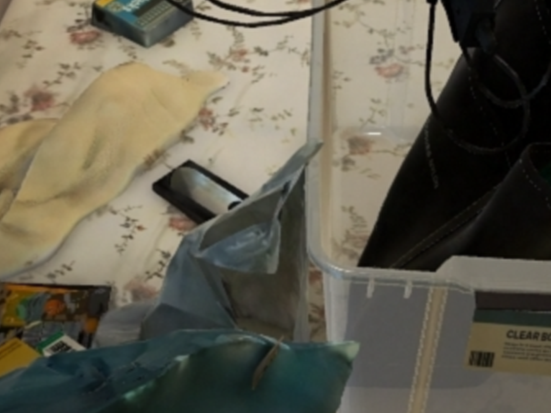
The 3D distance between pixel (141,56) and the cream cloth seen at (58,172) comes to 0.24 m.
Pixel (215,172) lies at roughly 1.68 m from the camera.
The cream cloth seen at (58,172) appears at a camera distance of 1.62 m.
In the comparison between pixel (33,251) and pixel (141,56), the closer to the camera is pixel (33,251).
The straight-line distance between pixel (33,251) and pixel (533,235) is 0.54 m.
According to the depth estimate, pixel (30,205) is 1.59 m from the camera.
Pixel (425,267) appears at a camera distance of 1.36 m.
